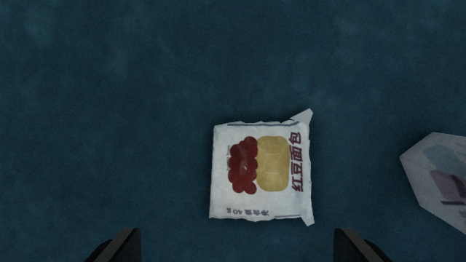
Lining the jaws up with the spot at pixel (218,157) requires a translation of 1.5 centimetres left and 1.4 centimetres up.
The spot at pixel (291,177) lies to the gripper's right.
For the fingertips to be even with the spot at pixel (291,177), the arm must advance 14.5 centimetres.
